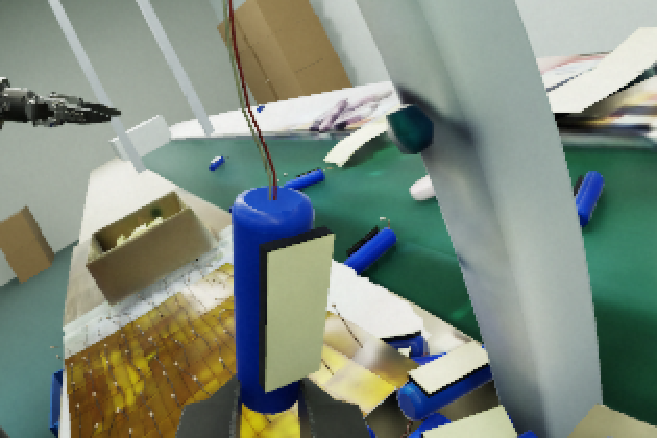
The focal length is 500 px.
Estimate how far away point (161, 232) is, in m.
0.63
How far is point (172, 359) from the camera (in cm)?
42.8
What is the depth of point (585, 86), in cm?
52.1
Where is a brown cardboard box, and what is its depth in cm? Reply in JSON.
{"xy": [136, 261], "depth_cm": 62.0}
